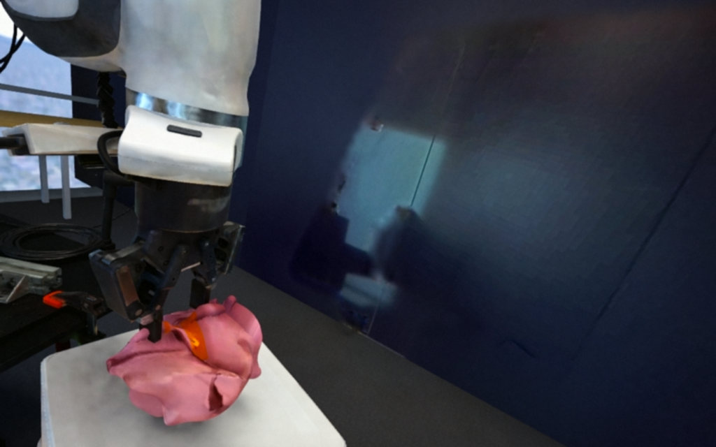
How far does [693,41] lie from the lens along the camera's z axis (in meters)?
1.128

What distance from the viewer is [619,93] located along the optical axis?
1.243 meters

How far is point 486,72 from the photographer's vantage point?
142.7 centimetres

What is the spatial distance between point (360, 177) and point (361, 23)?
850 millimetres

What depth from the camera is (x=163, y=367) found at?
0.272 meters

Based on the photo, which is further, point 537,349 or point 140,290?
point 537,349

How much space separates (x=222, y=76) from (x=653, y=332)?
1.939 metres

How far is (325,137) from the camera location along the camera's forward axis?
1.848m

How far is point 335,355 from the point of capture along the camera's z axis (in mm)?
1771

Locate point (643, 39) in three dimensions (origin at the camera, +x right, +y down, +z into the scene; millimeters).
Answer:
(1155, -745, 1183)

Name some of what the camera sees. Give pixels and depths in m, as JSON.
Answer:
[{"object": "pink shirt", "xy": [196, 372], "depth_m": 0.283}]

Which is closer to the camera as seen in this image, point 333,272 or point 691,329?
point 691,329

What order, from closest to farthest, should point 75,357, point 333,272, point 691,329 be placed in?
point 75,357 < point 691,329 < point 333,272

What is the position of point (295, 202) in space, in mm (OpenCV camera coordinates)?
(-435, -143, 2034)

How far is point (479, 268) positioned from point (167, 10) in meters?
1.671

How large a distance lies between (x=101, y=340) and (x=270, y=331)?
4.750 ft

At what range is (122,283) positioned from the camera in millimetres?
226

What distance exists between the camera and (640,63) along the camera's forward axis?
47.24 inches
